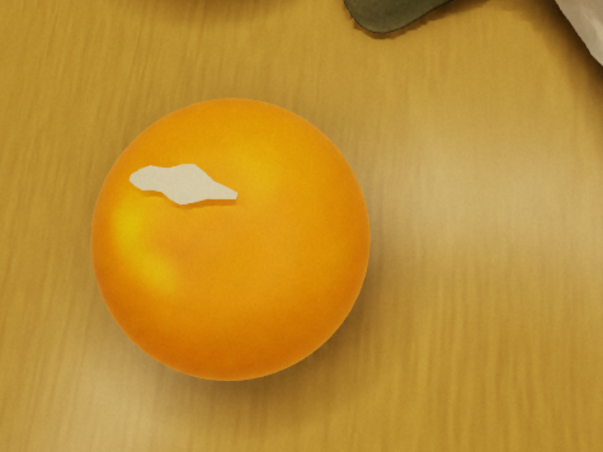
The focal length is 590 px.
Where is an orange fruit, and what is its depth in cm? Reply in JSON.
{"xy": [231, 273], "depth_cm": 13.0}
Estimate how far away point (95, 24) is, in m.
0.224
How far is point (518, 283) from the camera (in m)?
0.181
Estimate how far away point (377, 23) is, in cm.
20.6
